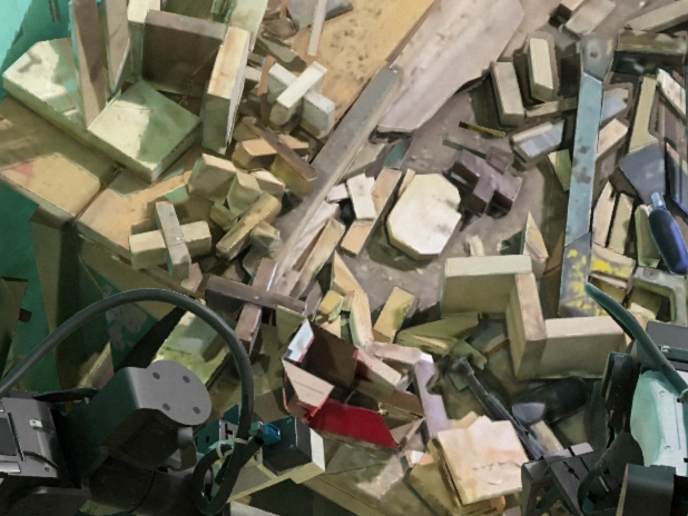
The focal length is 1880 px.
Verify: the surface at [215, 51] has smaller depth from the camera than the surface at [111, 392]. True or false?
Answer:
false
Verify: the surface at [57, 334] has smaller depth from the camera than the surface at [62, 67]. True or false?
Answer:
true
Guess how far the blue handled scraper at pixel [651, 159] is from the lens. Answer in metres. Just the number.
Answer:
2.01
